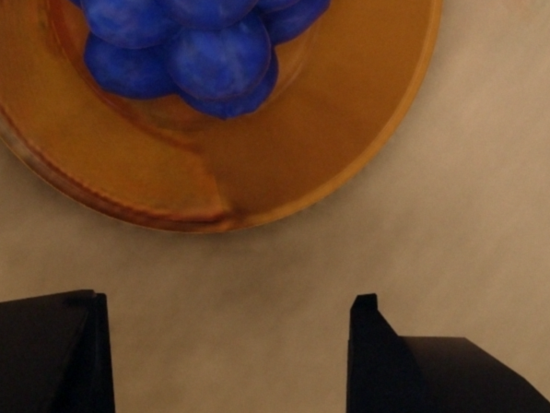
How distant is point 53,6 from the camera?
149 mm

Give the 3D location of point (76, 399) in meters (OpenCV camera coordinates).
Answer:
(-0.013, 0.013, 0.056)

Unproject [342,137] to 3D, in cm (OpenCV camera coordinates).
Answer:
(1.2, -1.2, 14.5)

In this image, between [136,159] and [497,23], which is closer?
[136,159]

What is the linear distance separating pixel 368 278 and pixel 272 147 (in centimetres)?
4.1

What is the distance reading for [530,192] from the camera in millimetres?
178

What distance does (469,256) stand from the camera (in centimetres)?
17.9

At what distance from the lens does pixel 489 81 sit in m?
0.171

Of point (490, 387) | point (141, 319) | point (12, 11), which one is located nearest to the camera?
point (490, 387)

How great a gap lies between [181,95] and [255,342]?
0.185 ft

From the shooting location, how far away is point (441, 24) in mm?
167

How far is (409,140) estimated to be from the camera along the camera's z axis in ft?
0.561

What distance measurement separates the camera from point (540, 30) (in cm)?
17.1

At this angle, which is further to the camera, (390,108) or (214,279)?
(214,279)

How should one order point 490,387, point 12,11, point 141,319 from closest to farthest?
point 490,387, point 12,11, point 141,319

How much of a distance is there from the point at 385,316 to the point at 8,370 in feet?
0.425

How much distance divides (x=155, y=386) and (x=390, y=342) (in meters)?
0.117

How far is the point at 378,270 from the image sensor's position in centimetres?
17.6

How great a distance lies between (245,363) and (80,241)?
0.043m

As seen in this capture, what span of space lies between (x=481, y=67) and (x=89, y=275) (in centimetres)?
8.9

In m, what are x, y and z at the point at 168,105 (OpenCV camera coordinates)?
(-0.020, -0.019, 0.156)

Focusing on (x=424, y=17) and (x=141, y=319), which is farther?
(x=141, y=319)

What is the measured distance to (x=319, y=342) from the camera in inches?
6.95
